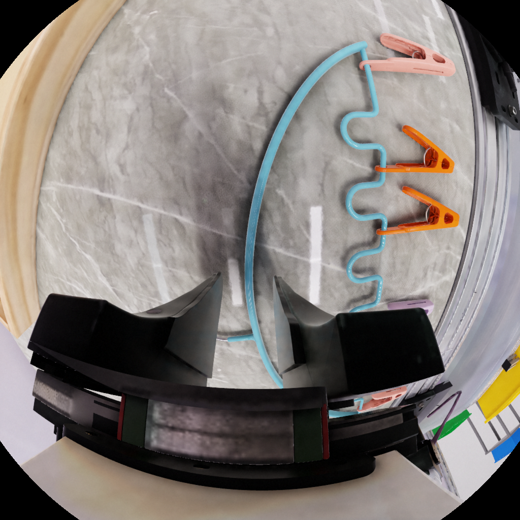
Operator: How much further along its pointing direction must the tool tip go to reach the level of the spot at (265, 41) (millimeters)? Return JSON.
Robot: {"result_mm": 88}
Operator: Is the spot at (188, 62) left or right of the gripper, and by how much (millimeters)? Return JSON. Use signs: + is right.
Robot: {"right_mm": -39}
Operator: What's the camera depth reading for the spot at (188, 62) (millimeters)? Return JSON.
Robot: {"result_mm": 97}
Operator: Which way is the spot at (265, 41) from the fingertips, left or right, and how far (millimeters)? Return JSON. Positive means right.
Robot: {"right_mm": 12}
Operator: Which way is the spot at (291, 70) from the gripper, left or right? Return JSON.
Robot: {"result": "right"}
Operator: Is the spot at (291, 70) beyond where the jaws end up after a 100 millimetres advance along their pointing direction? Return JSON.
Robot: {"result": false}
